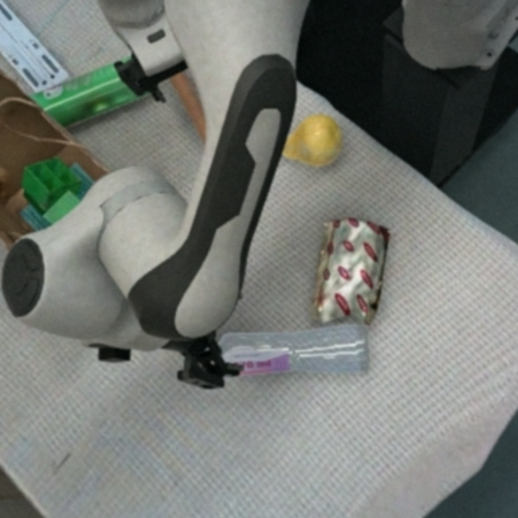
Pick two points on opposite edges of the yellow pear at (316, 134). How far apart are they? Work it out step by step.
True size ≈ 7.6 cm
Edges: (307, 164), (323, 115)
Size in pixels = √((323 - 307)² + (164 - 115)²) = 52 px
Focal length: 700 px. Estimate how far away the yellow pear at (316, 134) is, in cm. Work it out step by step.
Depth = focal length · true size / size in pixels = 700 · 7.6 / 52 = 102.3 cm
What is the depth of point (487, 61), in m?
1.09
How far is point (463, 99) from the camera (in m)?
1.21
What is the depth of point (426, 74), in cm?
112.7
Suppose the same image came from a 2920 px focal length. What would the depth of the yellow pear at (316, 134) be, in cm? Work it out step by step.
Depth = focal length · true size / size in pixels = 2920 · 7.6 / 52 = 426.8 cm
